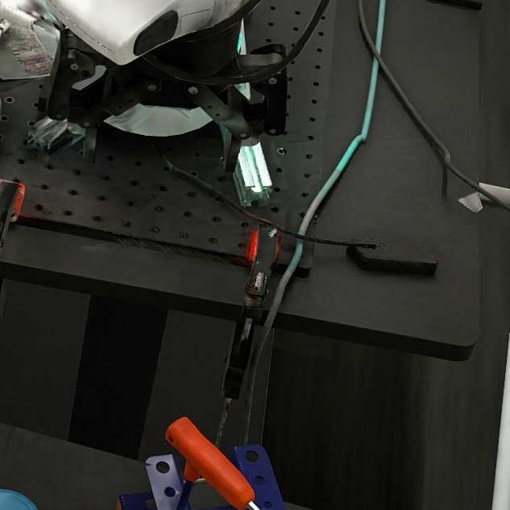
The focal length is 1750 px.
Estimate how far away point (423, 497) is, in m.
2.60
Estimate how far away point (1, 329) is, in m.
2.31
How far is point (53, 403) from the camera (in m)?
2.24
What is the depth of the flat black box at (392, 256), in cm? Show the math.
Physical size ≈ 8.1 cm
Endpoints: (345, 252), (438, 260)
Apparent size = √((438 - 345)² + (260 - 252)²) = 93 px
Distance from the camera = focal length × physical size / apparent size = 1750 × 8.1 / 93 = 152.4 cm
